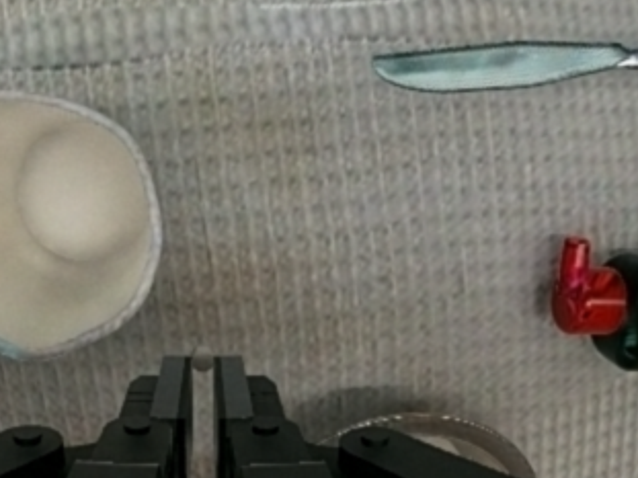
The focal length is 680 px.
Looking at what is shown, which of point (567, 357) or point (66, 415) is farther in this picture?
point (567, 357)

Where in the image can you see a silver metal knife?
(507, 72)

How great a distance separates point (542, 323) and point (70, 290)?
19.8 cm

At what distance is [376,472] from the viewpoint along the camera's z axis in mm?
103

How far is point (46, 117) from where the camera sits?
0.698ft

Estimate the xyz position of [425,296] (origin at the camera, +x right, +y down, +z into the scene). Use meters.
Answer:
(0.044, 0.024, 0.279)

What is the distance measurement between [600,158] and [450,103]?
0.076m

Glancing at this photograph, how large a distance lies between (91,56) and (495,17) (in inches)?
6.45

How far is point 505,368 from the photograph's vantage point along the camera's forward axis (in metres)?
0.291

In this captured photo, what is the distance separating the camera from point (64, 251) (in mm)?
246

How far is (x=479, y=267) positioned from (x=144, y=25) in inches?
6.57

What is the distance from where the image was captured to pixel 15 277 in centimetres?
21.0

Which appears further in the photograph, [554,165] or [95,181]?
[554,165]

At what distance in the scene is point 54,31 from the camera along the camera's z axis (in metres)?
0.236

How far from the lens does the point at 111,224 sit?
248mm

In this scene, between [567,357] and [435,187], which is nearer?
[435,187]

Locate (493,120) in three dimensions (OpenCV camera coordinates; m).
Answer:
(0.073, -0.048, 0.271)

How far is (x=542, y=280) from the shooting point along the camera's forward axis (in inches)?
11.30

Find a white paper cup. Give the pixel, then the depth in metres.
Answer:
(56, 214), 0.244 metres
